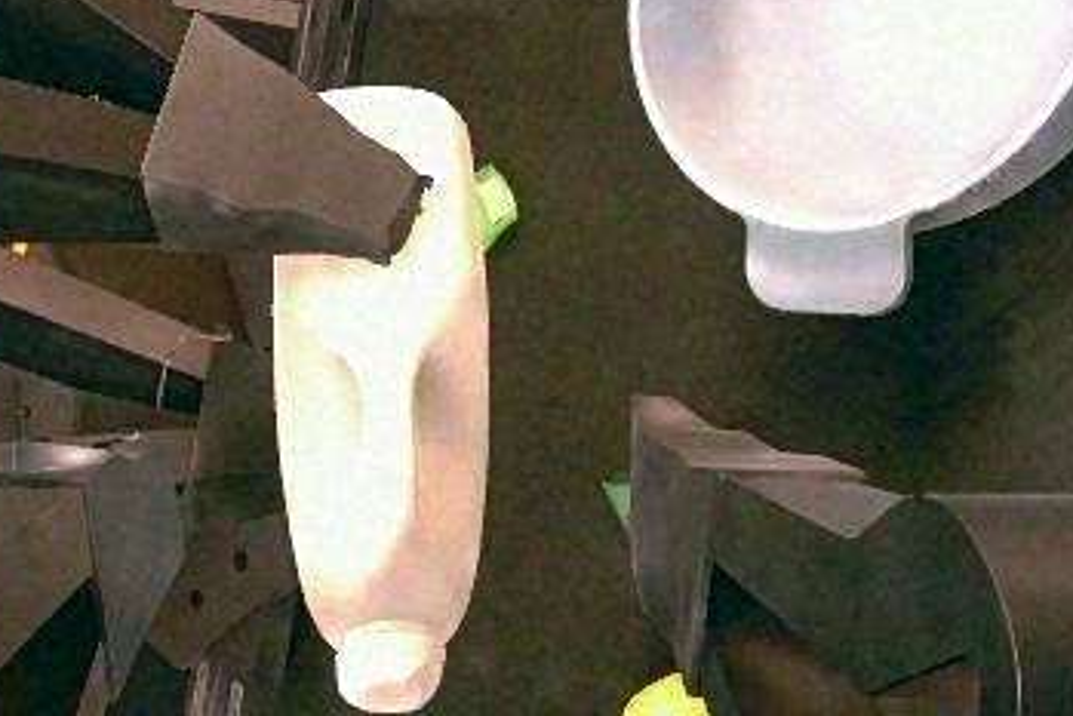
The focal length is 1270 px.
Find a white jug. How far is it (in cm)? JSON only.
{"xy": [342, 345], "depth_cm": 13.7}
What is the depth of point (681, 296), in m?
0.37
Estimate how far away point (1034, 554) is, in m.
0.08
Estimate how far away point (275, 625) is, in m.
0.47
